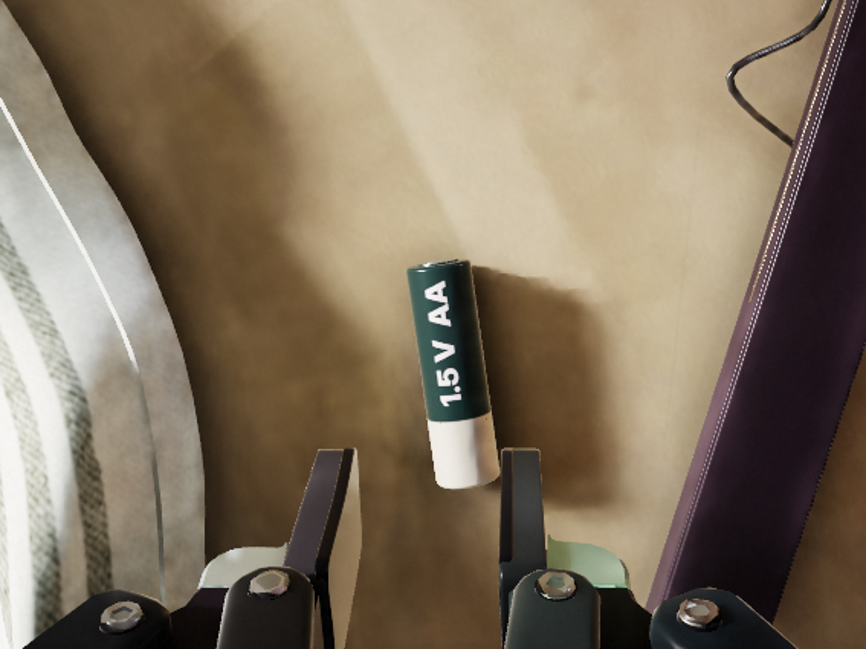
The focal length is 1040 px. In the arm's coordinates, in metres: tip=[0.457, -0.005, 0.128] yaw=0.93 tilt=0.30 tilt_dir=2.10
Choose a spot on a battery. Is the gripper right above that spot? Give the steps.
Battery: at (466, 463)
Spot straight below the gripper: (417, 437)
Error right in the picture ≈ 0.009 m
Error up in the picture ≈ -0.002 m
Picture right, in the arm's axes = (cos(yaw), sin(yaw)) = (cos(0.93), sin(0.93)) = (0.598, 0.802)
Picture up, in the arm's axes = (-sin(yaw), cos(yaw)) = (-0.802, 0.598)
Move = error right · picture right + error up · picture up = 0.009 · (0.598, 0.802) + (-0.002) · (-0.802, 0.598) = (0.007, 0.006) m
New position = tip + move = (0.457, -0.005) + (0.007, 0.006) = (0.464, 0.001) m
Distance to move = √(0.007² + 0.006²) = 0.009 m
Lined up (within 0.02 m)? 0.009 < 0.02, so yes
